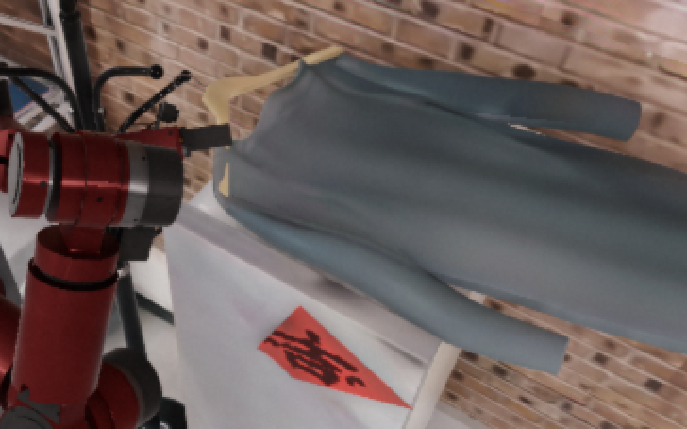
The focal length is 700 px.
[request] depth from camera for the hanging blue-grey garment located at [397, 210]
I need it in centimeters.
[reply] 108.9
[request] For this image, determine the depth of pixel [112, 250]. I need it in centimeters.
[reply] 64.7
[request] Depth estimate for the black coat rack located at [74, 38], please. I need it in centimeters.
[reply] 106.1
